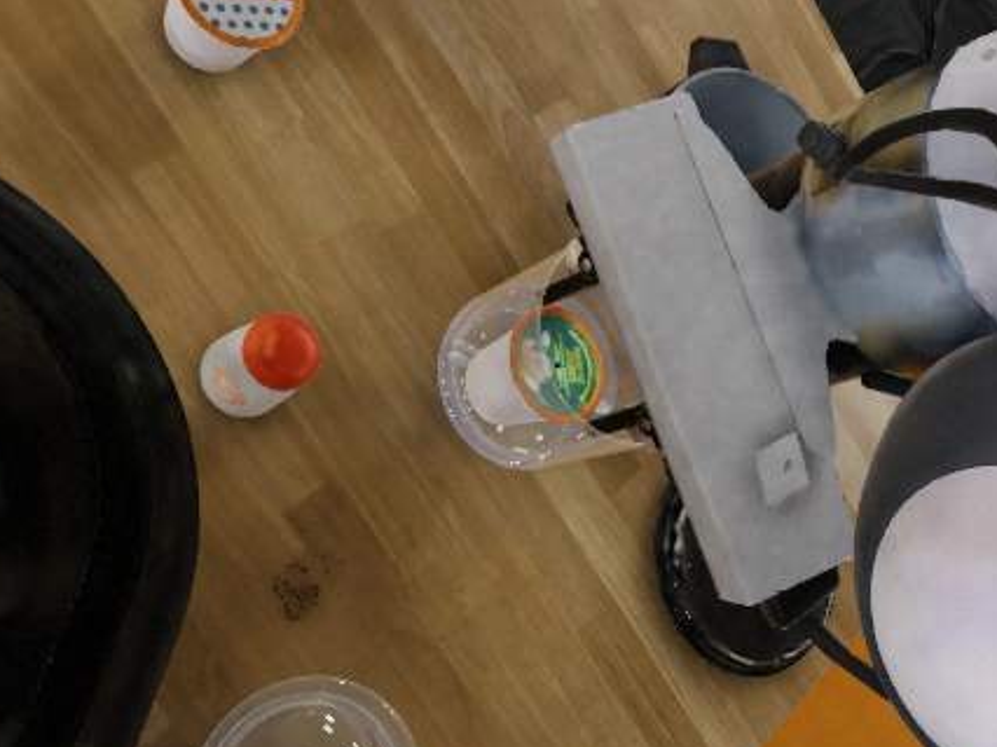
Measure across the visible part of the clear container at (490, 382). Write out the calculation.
True size ≈ 8.1 cm
Opposite edges: (493, 288), (558, 465)
Size in pixels = sqrt((558 - 493)^2 + (465 - 288)^2) = 189 px
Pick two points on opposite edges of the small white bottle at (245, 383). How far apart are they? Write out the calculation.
True size ≈ 3.2 cm
Opposite edges: (217, 342), (264, 411)
Size in pixels = sqrt((264 - 217)^2 + (411 - 342)^2) = 83 px
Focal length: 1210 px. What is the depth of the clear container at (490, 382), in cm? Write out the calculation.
Distance from the camera = focal length * true size / size in pixels = 1210 * 8.1 / 189 = 51.9 cm
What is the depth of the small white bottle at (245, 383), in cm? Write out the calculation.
Distance from the camera = focal length * true size / size in pixels = 1210 * 3.2 / 83 = 46.7 cm
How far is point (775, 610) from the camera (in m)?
0.323
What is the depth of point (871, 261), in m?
0.324
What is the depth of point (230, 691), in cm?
46.6
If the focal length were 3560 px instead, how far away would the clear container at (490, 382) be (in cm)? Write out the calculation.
Distance from the camera = focal length * true size / size in pixels = 3560 * 8.1 / 189 = 152.6 cm
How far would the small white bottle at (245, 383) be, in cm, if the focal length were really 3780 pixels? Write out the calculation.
Distance from the camera = focal length * true size / size in pixels = 3780 * 3.2 / 83 = 145.7 cm
